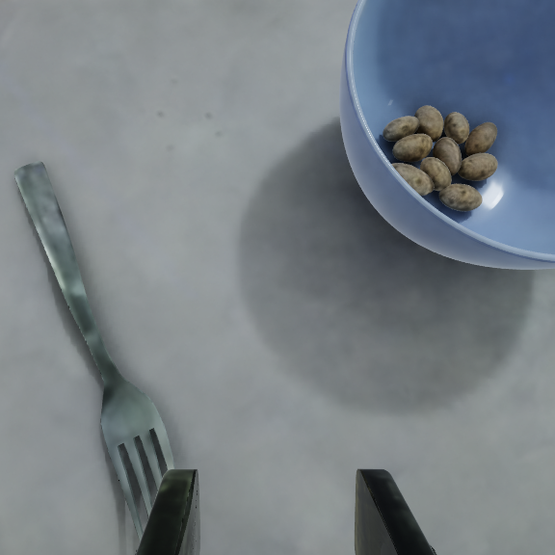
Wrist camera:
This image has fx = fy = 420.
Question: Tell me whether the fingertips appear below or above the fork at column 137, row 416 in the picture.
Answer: below

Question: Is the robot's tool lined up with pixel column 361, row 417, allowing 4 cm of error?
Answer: no

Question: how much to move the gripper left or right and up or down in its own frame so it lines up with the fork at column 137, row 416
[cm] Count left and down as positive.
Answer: 5.9, 2.7

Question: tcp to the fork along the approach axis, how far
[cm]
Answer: 9.8

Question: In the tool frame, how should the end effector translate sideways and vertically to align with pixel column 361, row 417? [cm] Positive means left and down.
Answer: -4.7, 3.1

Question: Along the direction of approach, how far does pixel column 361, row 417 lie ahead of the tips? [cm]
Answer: 10.6

